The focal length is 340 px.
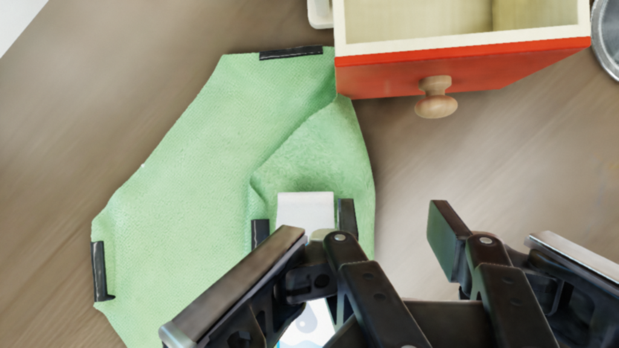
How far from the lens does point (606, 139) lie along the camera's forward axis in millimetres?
240

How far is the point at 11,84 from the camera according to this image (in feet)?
0.912

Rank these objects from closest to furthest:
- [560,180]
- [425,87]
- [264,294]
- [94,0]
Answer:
[264,294] < [425,87] < [560,180] < [94,0]

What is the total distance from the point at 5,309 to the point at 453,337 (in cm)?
35.6

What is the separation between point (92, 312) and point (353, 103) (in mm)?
266

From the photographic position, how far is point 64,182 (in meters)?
0.276

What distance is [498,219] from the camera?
24.8 centimetres

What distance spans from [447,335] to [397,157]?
0.179 meters

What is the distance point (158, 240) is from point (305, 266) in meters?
0.191

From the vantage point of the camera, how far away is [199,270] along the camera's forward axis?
0.874ft

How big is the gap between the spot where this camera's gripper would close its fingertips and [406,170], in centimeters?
9.0

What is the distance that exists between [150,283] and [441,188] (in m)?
0.234

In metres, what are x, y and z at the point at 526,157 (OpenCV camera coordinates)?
(0.155, -0.012, 0.245)

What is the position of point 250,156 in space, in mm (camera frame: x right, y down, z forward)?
(-45, -13, 261)

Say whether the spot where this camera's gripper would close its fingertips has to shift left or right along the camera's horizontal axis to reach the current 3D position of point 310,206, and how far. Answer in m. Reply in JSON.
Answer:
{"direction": "left", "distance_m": 0.039}

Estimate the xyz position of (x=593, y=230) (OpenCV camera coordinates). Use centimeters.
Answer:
(20.0, 4.0, 24.2)

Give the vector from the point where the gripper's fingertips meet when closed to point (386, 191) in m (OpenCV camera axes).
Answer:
(0.017, -0.008, 0.083)

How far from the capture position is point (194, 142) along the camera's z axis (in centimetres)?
26.4

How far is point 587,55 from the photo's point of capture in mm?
239

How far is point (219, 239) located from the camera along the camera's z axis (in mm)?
265

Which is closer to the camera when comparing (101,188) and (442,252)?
(442,252)

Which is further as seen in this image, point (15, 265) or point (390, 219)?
point (15, 265)

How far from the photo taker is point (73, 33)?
27.2cm

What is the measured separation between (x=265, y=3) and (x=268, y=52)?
0.043 metres

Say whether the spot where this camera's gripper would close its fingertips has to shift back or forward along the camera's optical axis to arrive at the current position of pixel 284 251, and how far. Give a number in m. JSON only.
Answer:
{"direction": "back", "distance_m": 0.061}

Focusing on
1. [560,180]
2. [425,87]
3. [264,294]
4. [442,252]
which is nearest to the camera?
[264,294]

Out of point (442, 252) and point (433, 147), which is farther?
point (433, 147)
